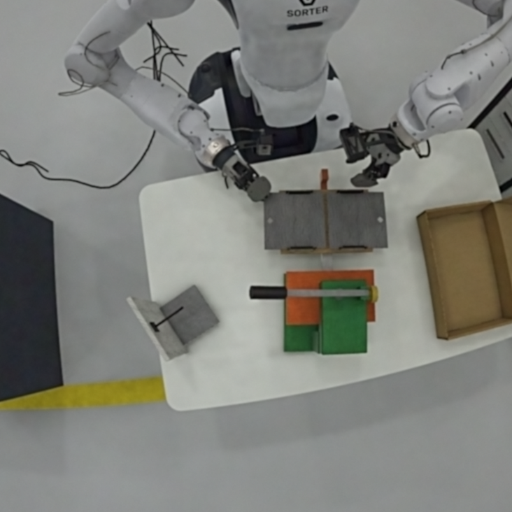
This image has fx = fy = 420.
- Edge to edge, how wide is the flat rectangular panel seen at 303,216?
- 0.142 m.
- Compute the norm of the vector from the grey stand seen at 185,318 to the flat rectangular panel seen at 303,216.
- 0.371 m.
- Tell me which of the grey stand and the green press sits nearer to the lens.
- The green press.
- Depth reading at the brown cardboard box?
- 0.901 m.
